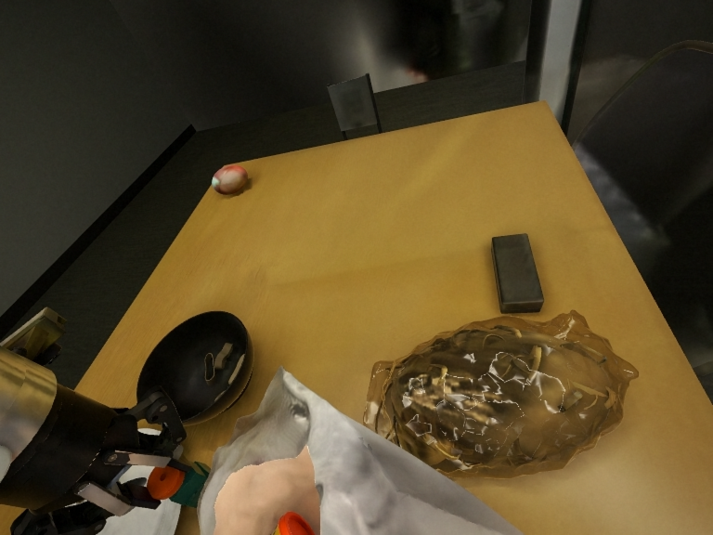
1. What distance separates the spot at (44, 459) from the camera (millimeters)?
212
2. From where the camera stands, is the orange disc at (163, 478) or the spot at (356, 373) closer?
orange disc at (163, 478)
3. Which is the more distant of the dark rectangular bar at (528, 297) and the spot at (477, 170)?
spot at (477, 170)
4. Looking at this photo, what's the depth of the spot at (325, 364) (millimeters)?
485
5. Q: distance between the orange disc at (163, 478) and the dark rectangular bar at (528, 297) (millimeters)?
475
